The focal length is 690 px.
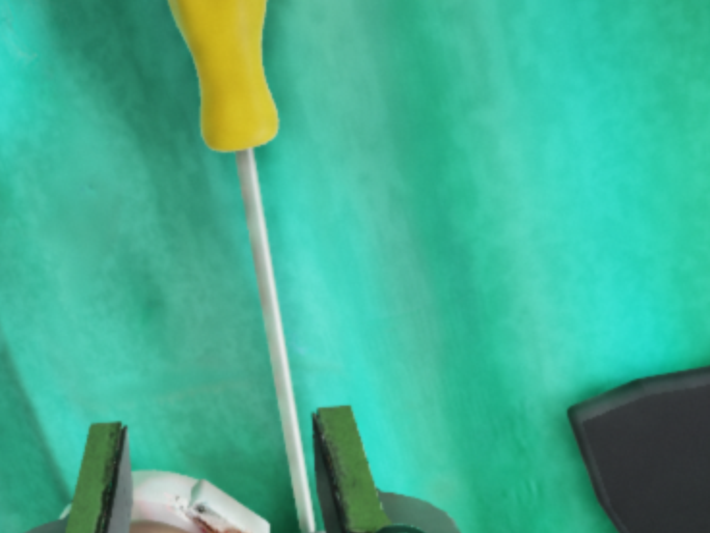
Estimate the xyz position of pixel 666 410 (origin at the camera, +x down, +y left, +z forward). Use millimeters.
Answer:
(44, -92, 235)

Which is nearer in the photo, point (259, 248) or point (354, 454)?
point (354, 454)

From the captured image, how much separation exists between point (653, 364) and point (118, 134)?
185 millimetres

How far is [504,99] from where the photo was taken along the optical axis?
21.6 cm

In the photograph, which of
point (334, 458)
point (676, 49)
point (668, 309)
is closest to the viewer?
point (334, 458)

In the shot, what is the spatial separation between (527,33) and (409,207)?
2.26 inches

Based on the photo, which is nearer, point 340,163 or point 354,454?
point 354,454

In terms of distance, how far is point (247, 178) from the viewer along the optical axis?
8.07 inches

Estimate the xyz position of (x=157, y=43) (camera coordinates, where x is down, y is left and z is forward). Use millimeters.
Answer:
(-69, 61, 207)

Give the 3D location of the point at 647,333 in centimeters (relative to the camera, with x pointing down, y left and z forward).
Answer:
(2.1, -8.7, 23.6)

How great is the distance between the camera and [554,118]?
217 mm

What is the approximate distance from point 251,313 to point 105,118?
0.268ft

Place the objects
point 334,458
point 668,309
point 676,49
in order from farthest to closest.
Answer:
point 668,309
point 676,49
point 334,458

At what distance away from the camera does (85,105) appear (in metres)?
0.214

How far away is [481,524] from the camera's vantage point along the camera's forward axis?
10.30 inches

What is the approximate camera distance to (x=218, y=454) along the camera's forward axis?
0.255 metres

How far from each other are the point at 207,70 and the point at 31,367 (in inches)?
5.18

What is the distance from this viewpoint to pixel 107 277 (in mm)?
231

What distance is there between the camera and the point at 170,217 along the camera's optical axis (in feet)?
0.740

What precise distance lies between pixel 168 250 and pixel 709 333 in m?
0.170

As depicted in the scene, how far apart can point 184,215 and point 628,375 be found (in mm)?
151

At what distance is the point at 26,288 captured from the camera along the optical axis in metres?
0.229
